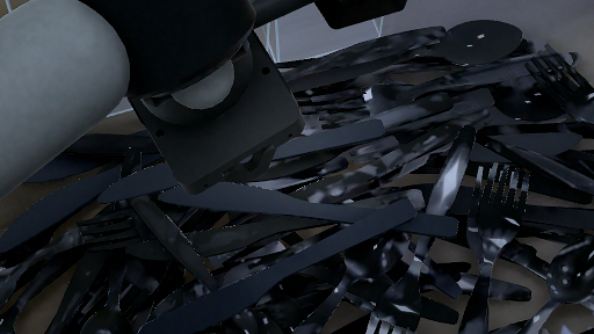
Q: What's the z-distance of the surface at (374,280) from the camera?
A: Approx. 1.183 m
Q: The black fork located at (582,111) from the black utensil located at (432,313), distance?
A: Approx. 0.168 m
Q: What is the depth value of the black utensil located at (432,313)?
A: Approx. 1.177 m
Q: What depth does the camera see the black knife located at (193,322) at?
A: Approx. 1.152 m
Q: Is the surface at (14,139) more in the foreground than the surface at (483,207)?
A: Yes
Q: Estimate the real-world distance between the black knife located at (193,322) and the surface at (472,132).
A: Approx. 0.203 m
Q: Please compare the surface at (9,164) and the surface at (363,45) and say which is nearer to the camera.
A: The surface at (9,164)
